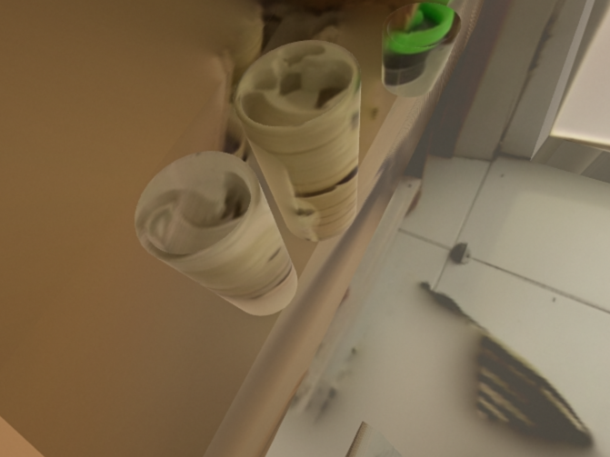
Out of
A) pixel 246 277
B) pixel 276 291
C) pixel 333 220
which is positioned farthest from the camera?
pixel 333 220

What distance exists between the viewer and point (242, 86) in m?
0.296

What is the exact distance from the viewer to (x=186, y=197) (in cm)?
29.1

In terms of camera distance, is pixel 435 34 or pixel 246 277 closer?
pixel 246 277

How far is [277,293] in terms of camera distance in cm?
36.9

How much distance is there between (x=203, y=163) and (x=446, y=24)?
399mm

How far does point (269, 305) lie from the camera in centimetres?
38.1

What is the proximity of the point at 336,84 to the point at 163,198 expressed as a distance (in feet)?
0.572

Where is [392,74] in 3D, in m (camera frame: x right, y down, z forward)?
(0.117, -0.208, 0.510)

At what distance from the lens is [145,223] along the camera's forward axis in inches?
10.30

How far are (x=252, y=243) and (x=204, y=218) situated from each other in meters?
0.046

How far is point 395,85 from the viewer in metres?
0.523

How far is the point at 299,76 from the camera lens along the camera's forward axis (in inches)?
12.84

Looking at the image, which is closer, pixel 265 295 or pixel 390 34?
pixel 265 295

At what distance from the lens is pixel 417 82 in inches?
19.97

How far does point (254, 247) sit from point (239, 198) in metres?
0.042

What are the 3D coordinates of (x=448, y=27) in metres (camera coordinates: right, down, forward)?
(0.184, -0.259, 0.494)
